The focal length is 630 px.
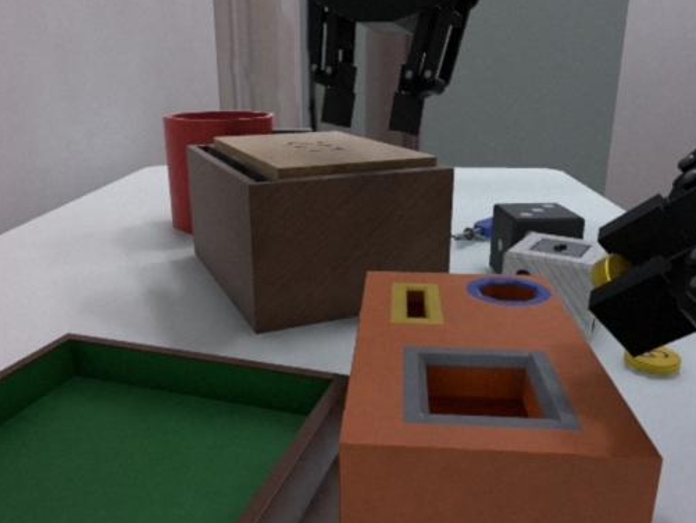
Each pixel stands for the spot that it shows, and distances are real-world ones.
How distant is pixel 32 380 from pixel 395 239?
201 millimetres

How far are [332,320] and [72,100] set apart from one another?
0.478 m

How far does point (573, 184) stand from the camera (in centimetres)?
76.7

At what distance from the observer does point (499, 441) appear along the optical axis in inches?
5.83

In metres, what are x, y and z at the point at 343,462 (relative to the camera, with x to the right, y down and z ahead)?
(-0.001, 0.048, 0.149)

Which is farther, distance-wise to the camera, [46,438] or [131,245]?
[131,245]

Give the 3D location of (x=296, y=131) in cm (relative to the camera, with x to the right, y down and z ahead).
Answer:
(-4.5, -11.4, 55.0)

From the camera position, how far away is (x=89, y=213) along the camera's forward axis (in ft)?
2.050

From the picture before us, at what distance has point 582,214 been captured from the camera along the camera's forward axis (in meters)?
0.618

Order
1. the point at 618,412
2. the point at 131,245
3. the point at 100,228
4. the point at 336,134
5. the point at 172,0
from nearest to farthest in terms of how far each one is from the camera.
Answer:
the point at 618,412, the point at 336,134, the point at 131,245, the point at 100,228, the point at 172,0

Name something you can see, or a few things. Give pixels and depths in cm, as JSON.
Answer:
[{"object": "lid", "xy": [325, 153], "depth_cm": 38.7}, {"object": "brown box", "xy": [296, 251], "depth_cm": 34.4}]

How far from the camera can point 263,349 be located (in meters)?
0.333

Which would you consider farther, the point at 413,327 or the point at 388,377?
the point at 413,327

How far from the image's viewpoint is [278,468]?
197mm

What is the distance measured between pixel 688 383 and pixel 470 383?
0.540 feet

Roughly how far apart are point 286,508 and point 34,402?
140 mm

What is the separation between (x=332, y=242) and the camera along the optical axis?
0.352 m

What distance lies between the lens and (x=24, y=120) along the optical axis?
59.1cm
